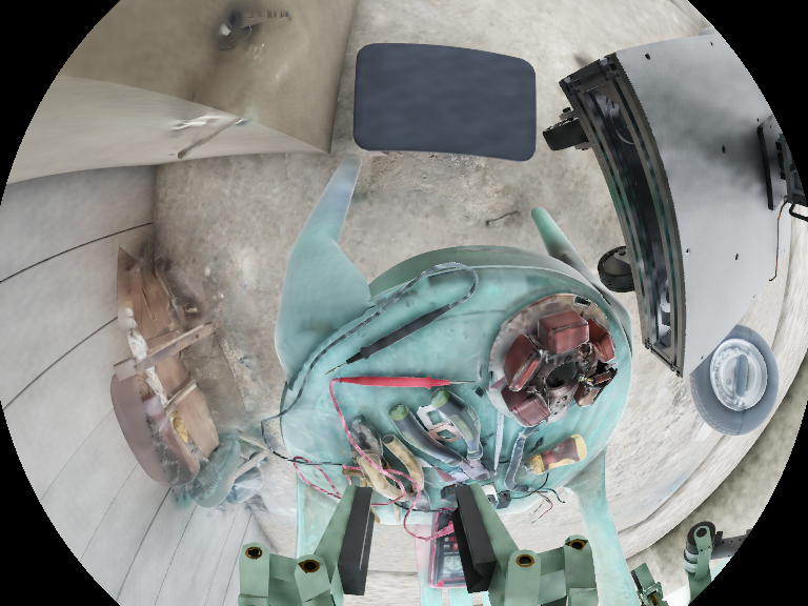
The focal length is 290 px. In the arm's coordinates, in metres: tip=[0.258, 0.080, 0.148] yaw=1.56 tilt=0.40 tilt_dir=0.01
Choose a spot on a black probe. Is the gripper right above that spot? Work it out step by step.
Black probe: at (380, 343)
Spot straight below the gripper: (408, 367)
Offset right in the picture: about -0.021 m
Offset up in the picture: about 0.027 m
Picture right, in the arm's axes = (cos(yaw), sin(yaw)) = (cos(1.56), sin(1.56)) = (0.011, 1.000)
Picture up, in the arm's axes = (-sin(yaw), cos(yaw)) = (-1.000, 0.011)
Move = offset right * picture right + offset up * picture up = -0.021 * (0.011, 1.000) + 0.027 * (-1.000, 0.011) = (-0.027, -0.021) m
Target = tip + move = (0.258, 0.080) + (-0.027, -0.021) = (0.231, 0.059) m
Length of the move = sqrt((-0.027)^2 + (-0.021)^2) = 0.034 m
Lined up (within 0.02 m)? 0.034 >= 0.02, so no
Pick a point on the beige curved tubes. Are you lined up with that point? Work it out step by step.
Beige curved tubes: at (422, 503)
Spot straight below the gripper: (408, 367)
Offset right in the picture: about 0.019 m
Offset up in the picture: about -0.214 m
Picture right, in the arm's axes = (cos(yaw), sin(yaw)) = (cos(1.56), sin(1.56)) = (0.011, 1.000)
Picture up, in the arm's axes = (-sin(yaw), cos(yaw)) = (-1.000, 0.011)
Move = offset right * picture right + offset up * picture up = 0.019 * (0.011, 1.000) + (-0.214) * (-1.000, 0.011) = (0.214, 0.017) m
Target = tip + move = (0.258, 0.080) + (0.214, 0.017) = (0.472, 0.097) m
Length of the move = sqrt(0.214^2 + 0.017^2) = 0.215 m
Lined up (within 0.02 m)? 0.215 >= 0.02, so no
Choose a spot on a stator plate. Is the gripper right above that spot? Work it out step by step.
Stator plate: at (577, 339)
Spot straight below the gripper: (408, 367)
Offset right in the picture: about 0.116 m
Offset up in the picture: about 0.042 m
Picture right, in the arm's axes = (cos(yaw), sin(yaw)) = (cos(1.56), sin(1.56)) = (0.011, 1.000)
Picture up, in the arm's axes = (-sin(yaw), cos(yaw)) = (-1.000, 0.011)
Move = offset right * picture right + offset up * picture up = 0.116 * (0.011, 1.000) + 0.042 * (-1.000, 0.011) = (-0.041, 0.116) m
Target = tip + move = (0.258, 0.080) + (-0.041, 0.116) = (0.217, 0.196) m
Length of the move = sqrt((-0.041)^2 + 0.116^2) = 0.123 m
Lined up (within 0.02 m)? 0.123 >= 0.02, so no
